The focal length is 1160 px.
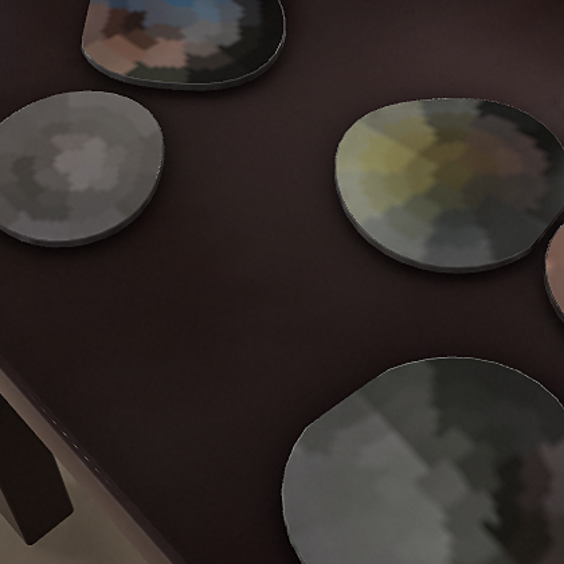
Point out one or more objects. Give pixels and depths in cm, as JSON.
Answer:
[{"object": "grey round coaster", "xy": [382, 484], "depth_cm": 30.6}, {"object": "blue round coaster", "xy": [243, 18], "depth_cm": 41.5}]

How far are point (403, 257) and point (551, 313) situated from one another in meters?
0.047

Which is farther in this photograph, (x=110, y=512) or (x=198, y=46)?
(x=198, y=46)

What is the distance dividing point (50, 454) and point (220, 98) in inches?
24.63

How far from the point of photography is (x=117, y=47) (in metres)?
0.407

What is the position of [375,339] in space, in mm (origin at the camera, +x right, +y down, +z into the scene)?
(27, 17, 337)

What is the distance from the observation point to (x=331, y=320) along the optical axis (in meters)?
0.342

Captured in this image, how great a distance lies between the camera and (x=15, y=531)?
104.4cm

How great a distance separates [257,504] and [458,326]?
0.080m

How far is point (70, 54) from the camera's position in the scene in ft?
1.349

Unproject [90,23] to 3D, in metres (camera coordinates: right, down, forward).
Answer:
(-0.069, -0.093, 0.415)

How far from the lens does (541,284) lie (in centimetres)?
34.7

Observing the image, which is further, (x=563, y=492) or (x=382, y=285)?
(x=382, y=285)

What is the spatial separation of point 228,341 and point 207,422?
0.087 feet

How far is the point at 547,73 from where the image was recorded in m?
0.400

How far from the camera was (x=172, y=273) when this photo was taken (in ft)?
1.159

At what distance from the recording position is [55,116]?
38.8 centimetres

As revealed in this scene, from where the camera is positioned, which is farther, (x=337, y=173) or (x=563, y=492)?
(x=337, y=173)
